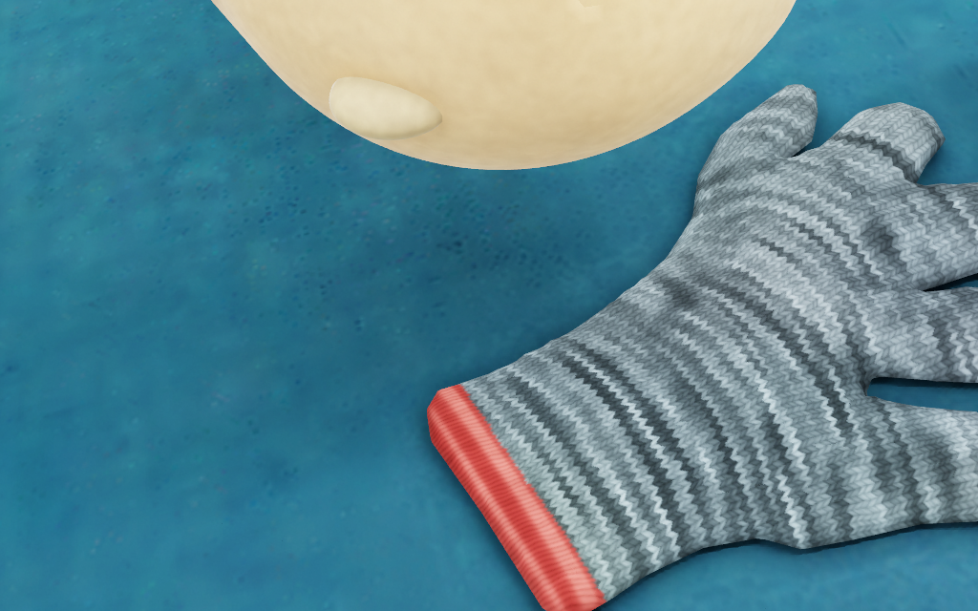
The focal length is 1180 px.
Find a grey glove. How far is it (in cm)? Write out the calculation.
Location: (646, 430)
Endpoints: (426, 409), (937, 290)
Size in pixels = √((937 − 426)² + (409 − 290)²) = 525 px
Actual size ≈ 12.6 cm
Distance = focal length × actual size / size in pixels = 1180 × 12.6 / 525 = 28.3 cm
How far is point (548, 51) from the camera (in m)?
0.155
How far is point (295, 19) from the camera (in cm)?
16.1
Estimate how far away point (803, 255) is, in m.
0.289
